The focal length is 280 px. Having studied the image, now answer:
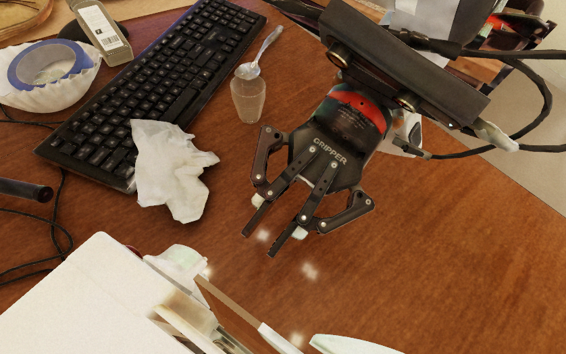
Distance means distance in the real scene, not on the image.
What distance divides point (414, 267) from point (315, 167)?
0.204 metres

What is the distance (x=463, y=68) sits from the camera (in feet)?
1.807

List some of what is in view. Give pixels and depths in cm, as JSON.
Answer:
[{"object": "black keyboard", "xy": [175, 98], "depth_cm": 45.3}, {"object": "white crumpled paper towel", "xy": [164, 165], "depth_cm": 36.8}, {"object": "clear cup", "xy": [249, 88], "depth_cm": 44.4}, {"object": "clear rectangular container", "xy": [111, 44], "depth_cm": 47.2}]

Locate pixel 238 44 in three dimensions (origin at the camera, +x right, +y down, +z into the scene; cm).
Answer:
(-8.1, -24.6, 54.2)

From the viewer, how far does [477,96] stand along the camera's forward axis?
0.605ft

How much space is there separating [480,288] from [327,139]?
28.1cm

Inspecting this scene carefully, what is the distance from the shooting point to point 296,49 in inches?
22.37

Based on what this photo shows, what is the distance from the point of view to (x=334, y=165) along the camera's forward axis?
0.259 metres

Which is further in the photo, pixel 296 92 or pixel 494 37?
pixel 494 37

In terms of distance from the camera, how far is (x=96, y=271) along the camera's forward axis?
13.4 centimetres

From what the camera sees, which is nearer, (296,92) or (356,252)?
(356,252)

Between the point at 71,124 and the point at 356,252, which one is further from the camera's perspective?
the point at 71,124

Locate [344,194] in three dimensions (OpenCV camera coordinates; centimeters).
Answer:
(8.9, 2.6, 39.7)

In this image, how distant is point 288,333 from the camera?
11.81 inches

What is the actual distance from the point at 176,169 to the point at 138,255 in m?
0.223

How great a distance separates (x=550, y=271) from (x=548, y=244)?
0.137 ft

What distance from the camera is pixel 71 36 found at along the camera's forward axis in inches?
19.99

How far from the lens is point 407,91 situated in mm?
204
